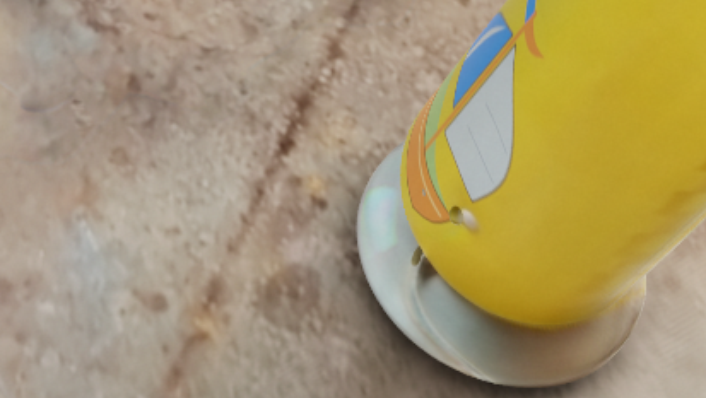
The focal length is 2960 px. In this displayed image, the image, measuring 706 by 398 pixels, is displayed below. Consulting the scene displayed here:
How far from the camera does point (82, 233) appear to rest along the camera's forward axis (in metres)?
0.963

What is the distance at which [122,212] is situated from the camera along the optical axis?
0.970 metres

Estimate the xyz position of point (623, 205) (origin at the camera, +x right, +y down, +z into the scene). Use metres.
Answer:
(0.080, 0.002, 0.875)

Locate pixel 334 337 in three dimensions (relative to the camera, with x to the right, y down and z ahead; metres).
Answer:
(-0.006, 0.045, 0.963)

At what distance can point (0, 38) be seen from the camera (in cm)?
99.5

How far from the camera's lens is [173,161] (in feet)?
3.229

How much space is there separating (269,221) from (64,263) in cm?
7.1

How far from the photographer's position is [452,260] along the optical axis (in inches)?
37.33

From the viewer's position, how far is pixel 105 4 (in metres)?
1.012

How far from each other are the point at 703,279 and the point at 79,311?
0.217 metres

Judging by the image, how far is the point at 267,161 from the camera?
0.992m

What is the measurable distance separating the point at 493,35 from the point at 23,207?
17.2 cm

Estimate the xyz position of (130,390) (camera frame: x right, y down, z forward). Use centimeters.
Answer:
(-7.1, 6.1, 93.7)

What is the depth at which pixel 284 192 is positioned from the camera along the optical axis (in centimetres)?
98.7

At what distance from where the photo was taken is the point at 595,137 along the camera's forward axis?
85.1 cm
